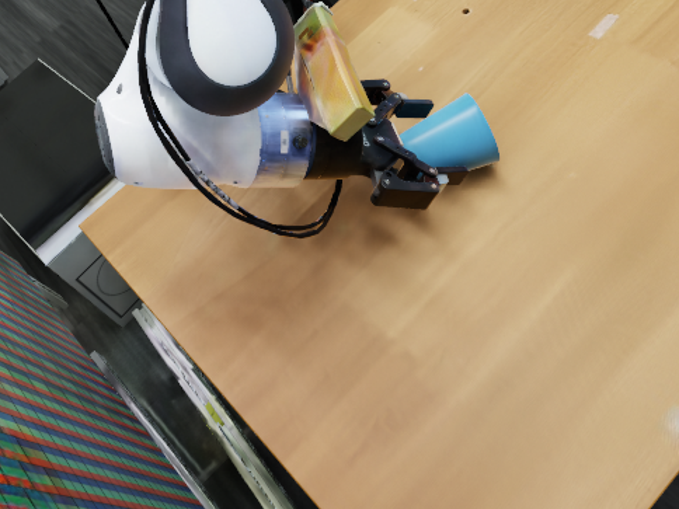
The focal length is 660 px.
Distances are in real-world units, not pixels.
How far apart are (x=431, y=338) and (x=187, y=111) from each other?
307mm

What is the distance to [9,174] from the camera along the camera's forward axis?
53.73 inches

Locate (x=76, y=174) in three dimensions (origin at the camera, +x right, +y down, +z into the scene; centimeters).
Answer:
(-55.6, -17.0, 133.2)

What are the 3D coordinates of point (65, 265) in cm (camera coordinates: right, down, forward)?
(-54.9, 2.0, 127.6)

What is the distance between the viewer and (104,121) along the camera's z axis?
50.7cm

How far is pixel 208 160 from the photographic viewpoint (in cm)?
54.0

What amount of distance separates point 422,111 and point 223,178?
0.247 metres

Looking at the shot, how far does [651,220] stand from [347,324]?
11.89 inches

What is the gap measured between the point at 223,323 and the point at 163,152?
0.222 meters

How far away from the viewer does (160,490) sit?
3.388ft

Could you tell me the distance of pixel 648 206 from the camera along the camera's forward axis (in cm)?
66.5

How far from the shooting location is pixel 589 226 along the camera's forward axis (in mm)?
665

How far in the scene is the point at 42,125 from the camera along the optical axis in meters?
1.415

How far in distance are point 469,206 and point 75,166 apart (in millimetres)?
959

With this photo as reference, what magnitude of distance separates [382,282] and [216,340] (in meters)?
0.177

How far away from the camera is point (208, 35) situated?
0.425 metres

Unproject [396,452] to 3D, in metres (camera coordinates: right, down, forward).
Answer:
(0.045, 0.168, 0.601)

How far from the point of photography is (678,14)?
759mm
